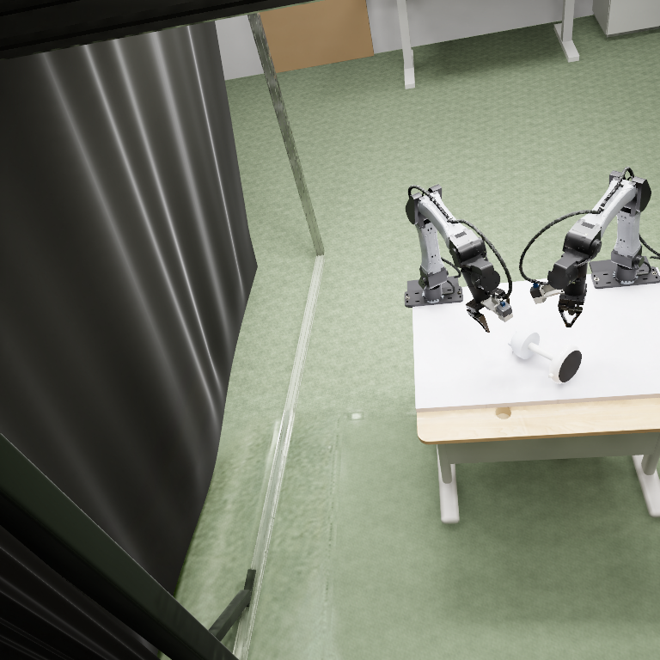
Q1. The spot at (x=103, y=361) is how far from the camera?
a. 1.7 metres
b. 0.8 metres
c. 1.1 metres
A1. a.

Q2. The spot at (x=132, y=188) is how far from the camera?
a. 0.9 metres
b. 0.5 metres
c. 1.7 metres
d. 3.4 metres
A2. c.

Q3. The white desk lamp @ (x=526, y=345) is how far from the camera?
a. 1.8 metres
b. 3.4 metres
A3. a.

